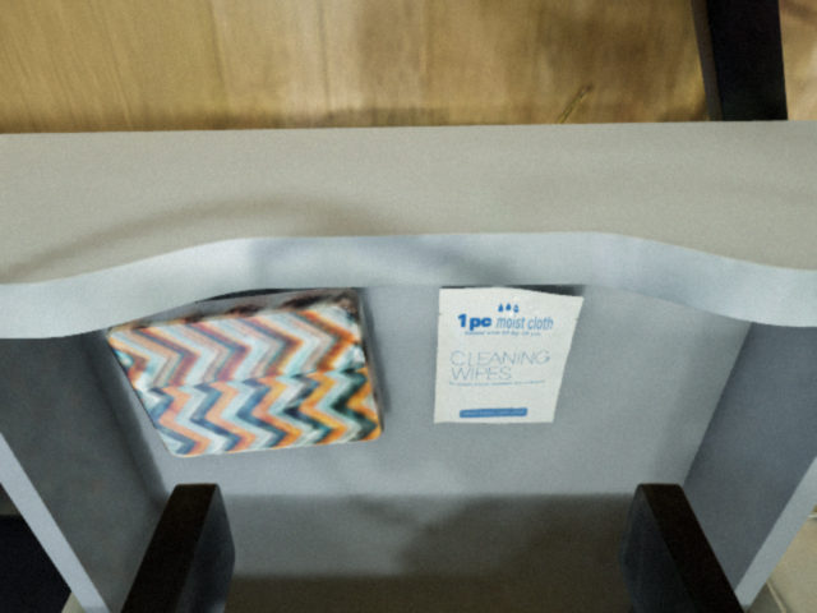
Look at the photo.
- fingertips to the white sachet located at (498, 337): 0.149 m
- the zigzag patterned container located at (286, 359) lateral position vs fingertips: 0.055 m left
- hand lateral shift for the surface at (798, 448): 0.146 m right
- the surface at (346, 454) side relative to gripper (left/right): Left
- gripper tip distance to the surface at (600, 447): 0.216 m
